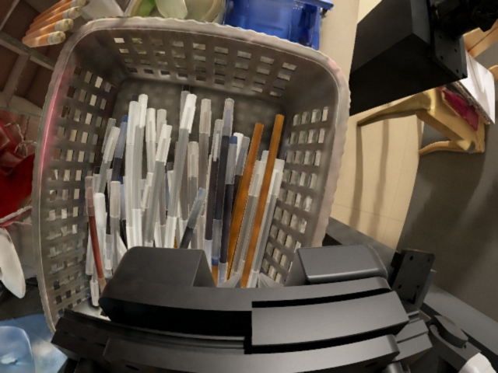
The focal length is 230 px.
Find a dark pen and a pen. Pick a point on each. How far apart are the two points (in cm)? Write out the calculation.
Dark pen: at (223, 144), depth: about 18.7 cm
Pen: at (131, 189), depth: about 18.5 cm
Difference in the image plane: about 8.9 cm
Depth difference = 18.7 - 18.5 = 0.2 cm
Straight-line distance = sqrt(difference in the image plane^2 + depth difference^2) = sqrt(8.9^2 + 0.2^2) = 8.9 cm
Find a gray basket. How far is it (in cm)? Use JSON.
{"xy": [319, 83], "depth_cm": 15.4}
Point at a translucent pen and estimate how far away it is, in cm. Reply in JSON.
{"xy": [173, 221], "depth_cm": 18.1}
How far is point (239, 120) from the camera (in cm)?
20.5
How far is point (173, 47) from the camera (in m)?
0.14
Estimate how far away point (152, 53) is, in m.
0.15
